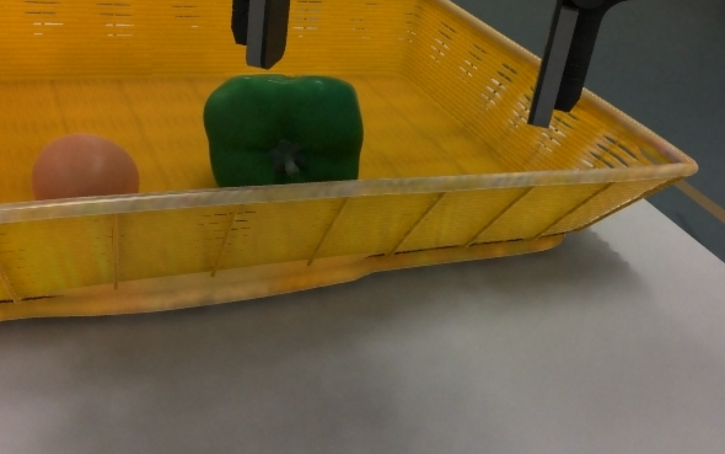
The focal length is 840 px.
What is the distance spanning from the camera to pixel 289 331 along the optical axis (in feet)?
1.256

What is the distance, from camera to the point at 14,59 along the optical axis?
0.552 metres

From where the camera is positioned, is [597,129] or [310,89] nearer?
[310,89]

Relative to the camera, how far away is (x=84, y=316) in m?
0.371

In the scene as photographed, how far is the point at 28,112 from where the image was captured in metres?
0.514

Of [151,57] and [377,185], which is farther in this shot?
[151,57]

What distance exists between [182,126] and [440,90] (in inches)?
7.80

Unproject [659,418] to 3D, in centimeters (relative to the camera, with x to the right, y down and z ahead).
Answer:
(13.0, 8.4, 36.6)

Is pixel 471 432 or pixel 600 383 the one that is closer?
pixel 471 432

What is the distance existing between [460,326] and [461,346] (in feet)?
0.050

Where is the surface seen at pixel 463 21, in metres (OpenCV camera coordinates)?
(0.075, -0.152, 0.623)

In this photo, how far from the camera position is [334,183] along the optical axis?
346 mm

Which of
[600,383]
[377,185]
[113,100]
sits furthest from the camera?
[113,100]

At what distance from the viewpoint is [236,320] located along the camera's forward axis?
38.4 centimetres

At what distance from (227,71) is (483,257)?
260 millimetres

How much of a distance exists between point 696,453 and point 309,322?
0.176 metres

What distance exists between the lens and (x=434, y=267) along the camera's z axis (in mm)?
447

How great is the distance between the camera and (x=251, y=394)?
34.4 cm

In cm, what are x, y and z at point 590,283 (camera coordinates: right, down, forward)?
(12.4, 3.1, 45.6)

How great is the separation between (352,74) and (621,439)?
0.383 m

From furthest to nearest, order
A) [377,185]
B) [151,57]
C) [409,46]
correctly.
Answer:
[409,46] → [151,57] → [377,185]

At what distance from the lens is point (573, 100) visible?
256 millimetres

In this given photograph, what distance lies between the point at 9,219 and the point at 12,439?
8.2 centimetres
